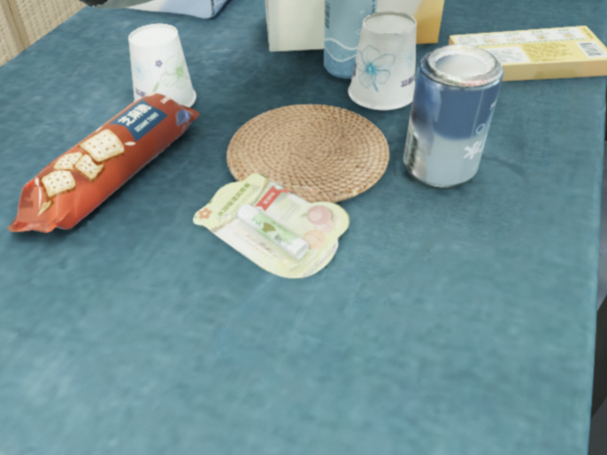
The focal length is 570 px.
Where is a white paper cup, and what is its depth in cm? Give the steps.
Pixel: (389, 44)
Endpoints: (380, 109), (384, 11)
Apparent size = √((384 - 380)² + (109 - 11)²) = 98 px
Actual size ≈ 10.2 cm
Depth = focal length · actual size / apparent size = 570 · 10.2 / 98 = 59.3 cm
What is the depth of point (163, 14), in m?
0.84
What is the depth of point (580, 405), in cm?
35.9
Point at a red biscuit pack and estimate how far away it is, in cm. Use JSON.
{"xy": [64, 179], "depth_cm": 49.3}
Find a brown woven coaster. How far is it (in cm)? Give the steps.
Pixel: (311, 144)
Endpoints: (238, 129), (384, 172)
Apparent size = √((384 - 238)² + (172 - 129)²) = 152 px
Actual size ≈ 15.6 cm
Depth = focal length · actual size / apparent size = 570 · 15.6 / 152 = 58.5 cm
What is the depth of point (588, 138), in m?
0.55
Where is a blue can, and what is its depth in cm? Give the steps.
Pixel: (434, 127)
Endpoints: (428, 187), (467, 45)
Apparent size = √((467 - 428)² + (187 - 45)²) = 147 px
Actual size ≈ 12.5 cm
Depth = focal length · actual size / apparent size = 570 · 12.5 / 147 = 48.5 cm
